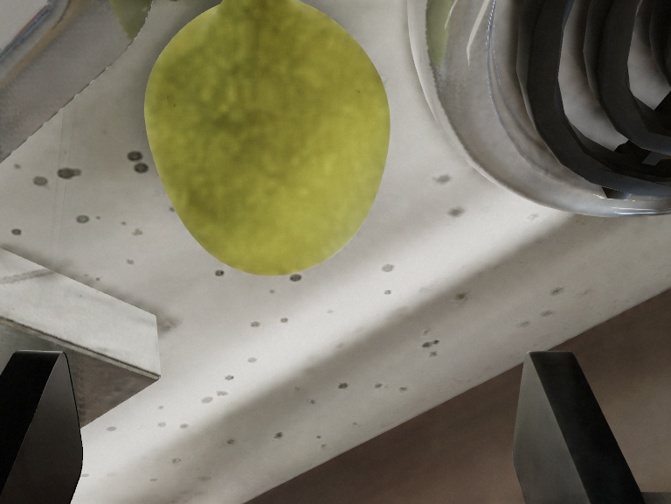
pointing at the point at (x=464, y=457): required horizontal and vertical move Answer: 2.0 inches to the right, 4.3 inches down.
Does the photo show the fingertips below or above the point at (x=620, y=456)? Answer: Above.
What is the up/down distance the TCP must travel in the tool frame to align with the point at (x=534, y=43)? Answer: 1.7 inches up.
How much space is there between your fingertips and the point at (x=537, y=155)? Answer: 2.8 inches.
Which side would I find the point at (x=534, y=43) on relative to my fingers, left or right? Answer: Right.
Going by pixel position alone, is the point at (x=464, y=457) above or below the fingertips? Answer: Below.
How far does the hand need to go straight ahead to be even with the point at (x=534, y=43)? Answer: 1.1 inches.
